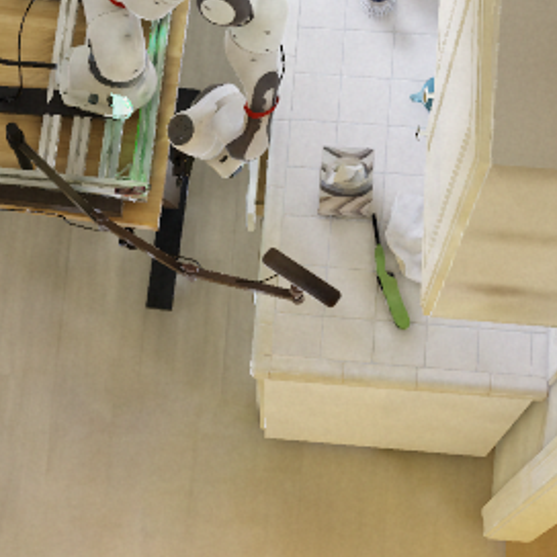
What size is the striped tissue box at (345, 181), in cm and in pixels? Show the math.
True size ≈ 15.2 cm
Edge pixels: (344, 214), (347, 147)
Size in the image = √((347 - 344)² + (214 - 147)²) = 67 px
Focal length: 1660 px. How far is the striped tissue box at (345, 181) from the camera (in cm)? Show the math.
Depth = focal length · true size / size in the image = 1660 · 15.2 / 67 = 376.6 cm
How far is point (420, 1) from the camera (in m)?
3.765
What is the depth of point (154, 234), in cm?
464.2
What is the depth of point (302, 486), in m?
4.427
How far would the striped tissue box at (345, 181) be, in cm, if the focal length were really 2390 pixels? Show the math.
Depth = focal length · true size / size in the image = 2390 · 15.2 / 67 = 542.2 cm
